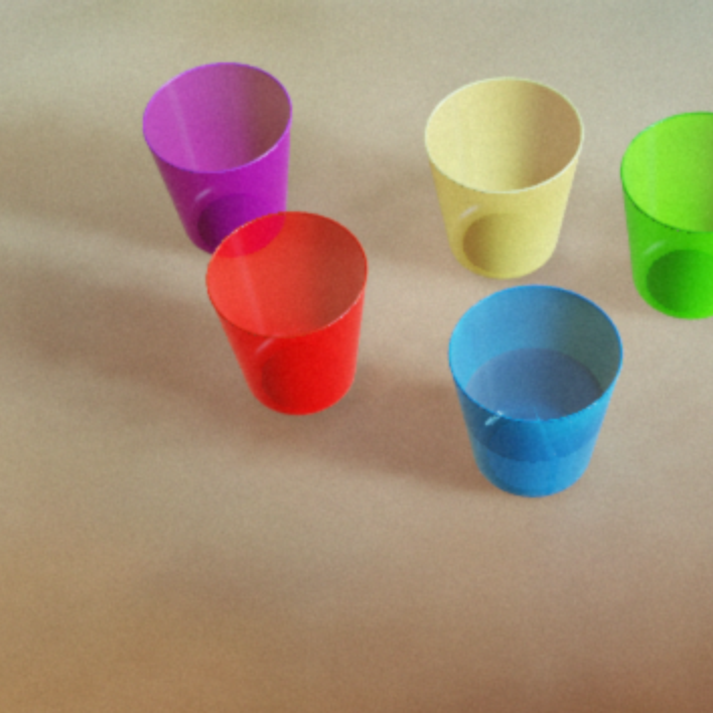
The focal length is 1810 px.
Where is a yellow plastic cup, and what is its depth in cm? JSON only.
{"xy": [490, 202], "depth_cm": 88.1}
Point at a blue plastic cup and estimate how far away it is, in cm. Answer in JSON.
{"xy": [518, 405], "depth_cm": 85.2}
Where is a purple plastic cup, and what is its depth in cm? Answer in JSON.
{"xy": [206, 146], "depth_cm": 98.8}
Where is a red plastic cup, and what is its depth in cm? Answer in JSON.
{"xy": [266, 321], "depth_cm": 93.5}
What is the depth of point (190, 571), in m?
0.878
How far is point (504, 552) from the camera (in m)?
0.858
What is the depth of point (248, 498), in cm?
89.6
